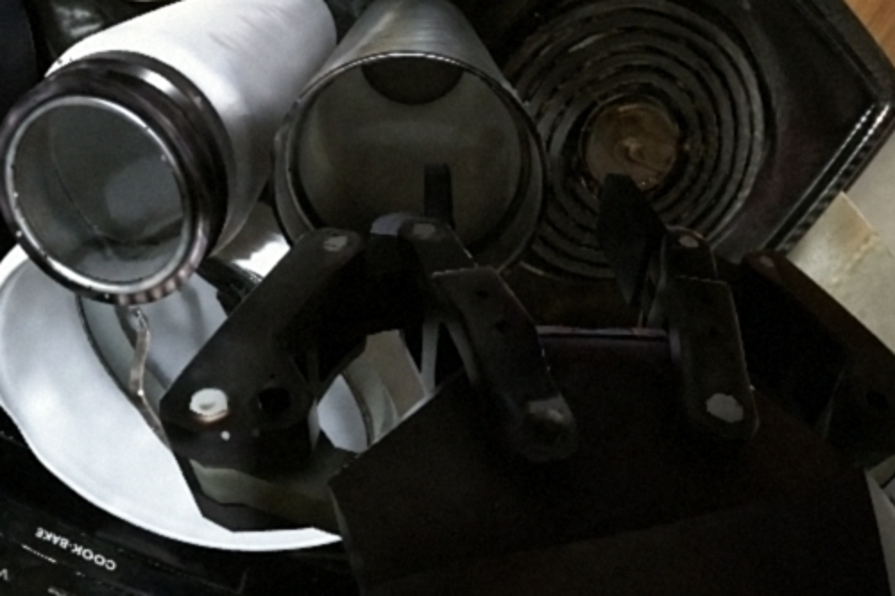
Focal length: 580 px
Horizontally speaking, is point [59, 484] right of the tool tip? Yes or no? -> No.
Can you confirm the white bottle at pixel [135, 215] lies to the right of the end effector? Yes or no? -> No.
Tell me how much farther the gripper must advance to line up with the white bottle. Answer in a sentence. -> Along where the gripper points, the separation between its tips and the white bottle is 12 millimeters.
What advance is still needed to bring the fingertips level with point [514, 179]? Answer in a sentence. -> The remaining forward travel before the fingers are even with point [514, 179] is 15 millimeters.
